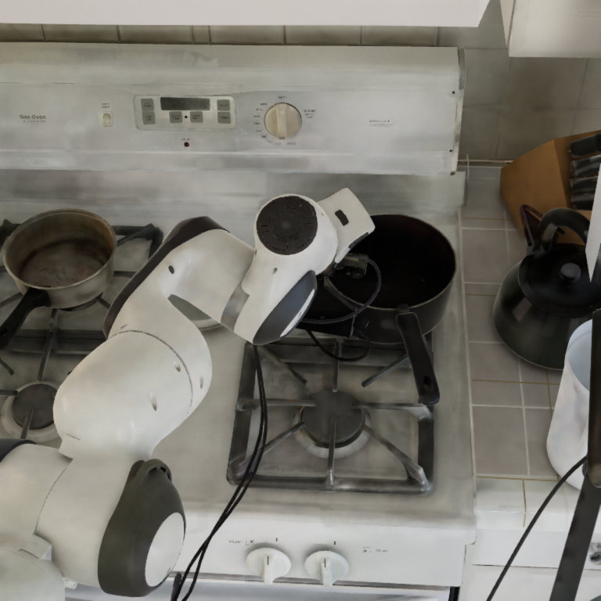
Tell me the distance from the viewpoint to pixel (345, 406). Report lengths in m. Use a full sentence. The depth of pixel (345, 406) is 1.58 m.
Say the depth of the burner grate @ (426, 444). Report lengths in m. Use a full sentence. The estimated depth of the burner grate @ (426, 444) from the camera is 1.53 m.
Work out how far pixel (526, 531) is from the camera's viewpoint. Report lengths in m. Use a full sentence. The distance from the camera to pixel (526, 531) is 1.09 m.
The stove knob @ (261, 558) vs the saucepan @ (45, 267), which is nearer the lens? Use a full sentence. Of the stove knob @ (261, 558) and the saucepan @ (45, 267), the camera is closer to the stove knob.
need distance the burner grate @ (426, 444) to the stove knob @ (261, 558)
Report lengths in m. Use a full sentence. The direct distance between the burner grate @ (426, 444) and the stove knob @ (261, 558) works out to 0.26 m.
How much distance separates the camera from pixel (68, 433) (m)? Use a full sentence. The estimated depth of pixel (68, 433) from the camera is 1.06 m.
does pixel (491, 512) exceed 0.9 m in distance from the camera
(yes/no) Yes
Need depth of pixel (20, 322) from the camera. Report lengths in m. Use a full sentence. The camera sees pixel (20, 322) at a depth of 1.59 m.
